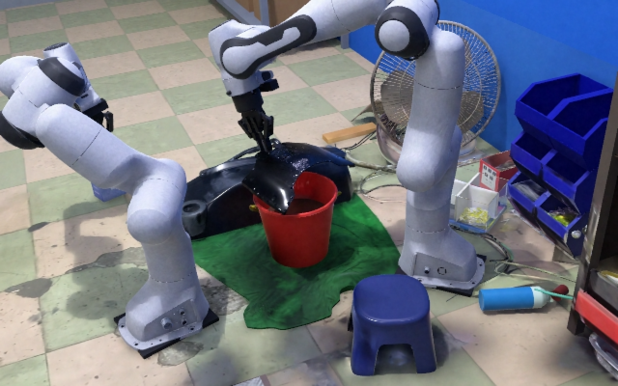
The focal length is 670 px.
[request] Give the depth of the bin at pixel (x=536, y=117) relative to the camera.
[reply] Looks like 1.75 meters.
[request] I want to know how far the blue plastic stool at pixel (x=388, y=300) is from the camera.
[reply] Approximately 1.48 meters.
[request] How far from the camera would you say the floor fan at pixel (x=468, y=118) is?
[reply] I'd estimate 2.15 meters.
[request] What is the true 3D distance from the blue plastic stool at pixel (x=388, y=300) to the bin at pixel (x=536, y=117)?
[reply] The distance is about 0.66 meters.
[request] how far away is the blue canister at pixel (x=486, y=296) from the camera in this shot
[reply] The blue canister at pixel (x=486, y=296) sits about 1.61 meters away.
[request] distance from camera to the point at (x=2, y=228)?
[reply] Maybe 2.07 meters.
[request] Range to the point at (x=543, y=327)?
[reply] Its depth is about 1.58 meters.
